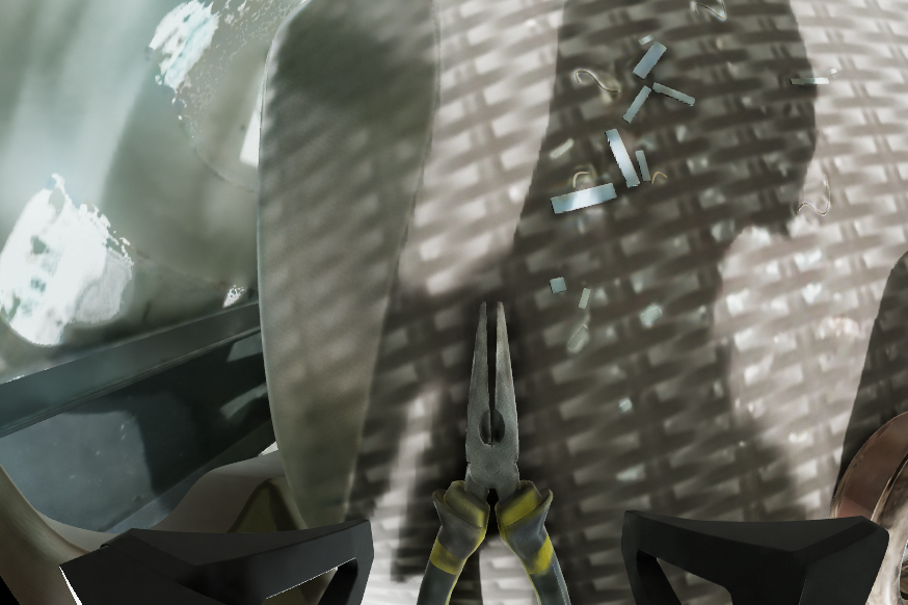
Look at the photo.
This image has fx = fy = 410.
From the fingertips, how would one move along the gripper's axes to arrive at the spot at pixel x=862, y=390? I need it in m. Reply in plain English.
My fingers reach the spot at pixel x=862, y=390 once I move 0.176 m right, 0.021 m up and 0.035 m forward.
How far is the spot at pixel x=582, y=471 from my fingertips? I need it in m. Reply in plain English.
The separation between the fingertips and the spot at pixel x=582, y=471 measures 0.066 m.
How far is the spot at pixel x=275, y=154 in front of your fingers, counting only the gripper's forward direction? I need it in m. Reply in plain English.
Moving straight along its axis, the tool tip reaches the level of the spot at pixel x=275, y=154 after 0.057 m.
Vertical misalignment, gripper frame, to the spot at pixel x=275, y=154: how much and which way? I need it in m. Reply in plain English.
The TCP, moving up or down in the tool frame to center on the spot at pixel x=275, y=154, needs to go 0.138 m up.
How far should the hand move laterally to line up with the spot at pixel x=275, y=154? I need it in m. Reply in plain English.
The side offset from the fingertips to the spot at pixel x=275, y=154 works out to 0.106 m left.
